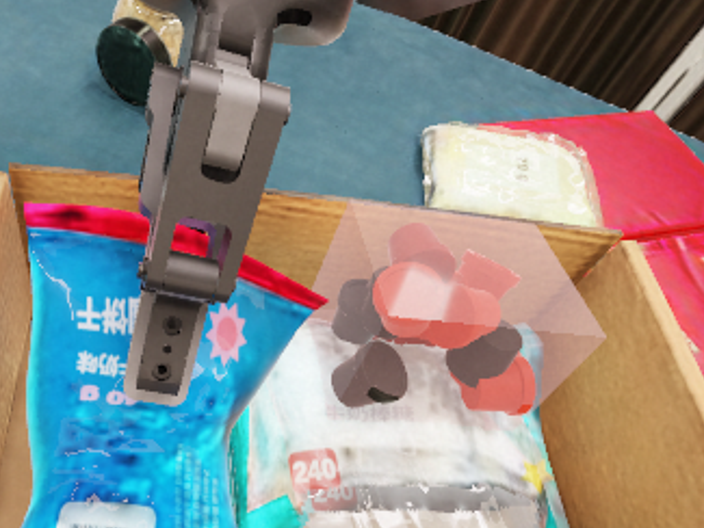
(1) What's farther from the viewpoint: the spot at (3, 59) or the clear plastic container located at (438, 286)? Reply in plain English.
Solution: Between the spot at (3, 59) and the clear plastic container located at (438, 286), the object deeper in the scene is the spot at (3, 59).
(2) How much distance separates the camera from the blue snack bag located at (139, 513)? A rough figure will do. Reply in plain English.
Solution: The distance from the camera to the blue snack bag located at (139, 513) is 8 inches.
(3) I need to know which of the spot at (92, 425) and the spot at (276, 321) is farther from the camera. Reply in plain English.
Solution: When the spot at (92, 425) and the spot at (276, 321) are compared by camera distance, the farther is the spot at (276, 321).
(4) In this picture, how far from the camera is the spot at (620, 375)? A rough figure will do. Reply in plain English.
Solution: From where the picture was taken, the spot at (620, 375) is about 15 inches away.
